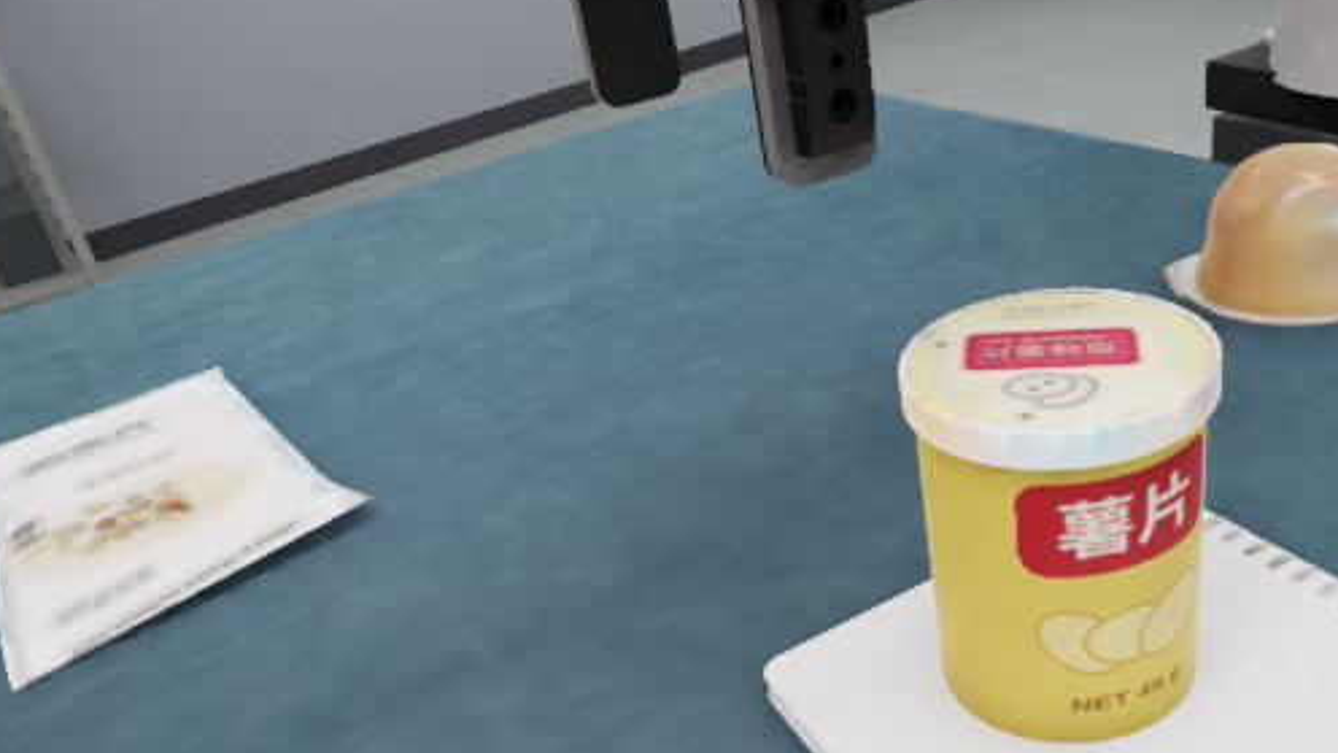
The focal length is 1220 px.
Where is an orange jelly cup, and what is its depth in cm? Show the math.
Position in the image: (1290, 214)
Edges: (1255, 154), (1297, 326)
Size in pixels = sqrt((1297 - 1255)^2 + (326 - 154)^2) = 177 px
Real size: about 7.1 cm
Distance from the camera = focal length * real size / size in pixels = 1220 * 7.1 / 177 = 48.9 cm
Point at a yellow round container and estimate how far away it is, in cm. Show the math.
Position in the image: (1053, 619)
Edges: (933, 592), (1200, 580)
Size in pixels = sqrt((1200 - 933)^2 + (592 - 580)^2) = 267 px
Real size: about 6.2 cm
Distance from the camera = focal length * real size / size in pixels = 1220 * 6.2 / 267 = 28.3 cm
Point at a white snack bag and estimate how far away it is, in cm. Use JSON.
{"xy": [165, 522], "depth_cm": 44.0}
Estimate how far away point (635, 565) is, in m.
0.397
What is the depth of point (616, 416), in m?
0.488
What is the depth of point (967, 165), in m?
0.691
